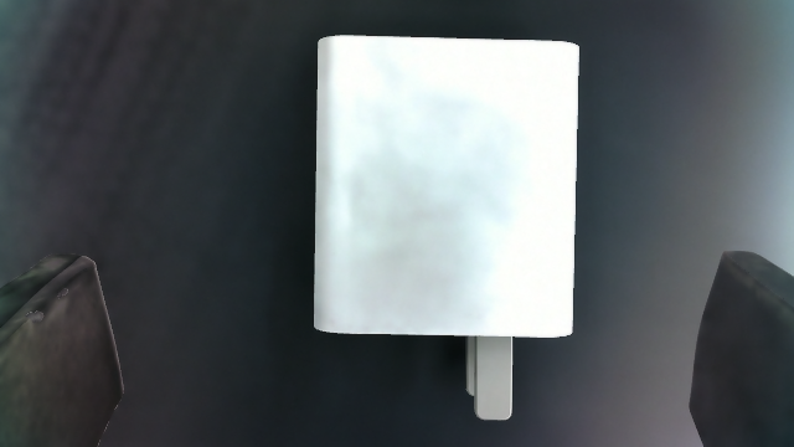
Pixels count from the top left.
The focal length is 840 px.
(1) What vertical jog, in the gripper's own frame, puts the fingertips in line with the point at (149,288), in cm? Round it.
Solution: down by 3
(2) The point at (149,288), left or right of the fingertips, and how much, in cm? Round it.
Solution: left by 5
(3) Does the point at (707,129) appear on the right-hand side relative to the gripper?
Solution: yes
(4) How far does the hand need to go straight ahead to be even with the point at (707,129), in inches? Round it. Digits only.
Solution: 3
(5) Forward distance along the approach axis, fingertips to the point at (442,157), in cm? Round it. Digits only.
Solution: 4
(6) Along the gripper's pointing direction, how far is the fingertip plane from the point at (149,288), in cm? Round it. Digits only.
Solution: 5
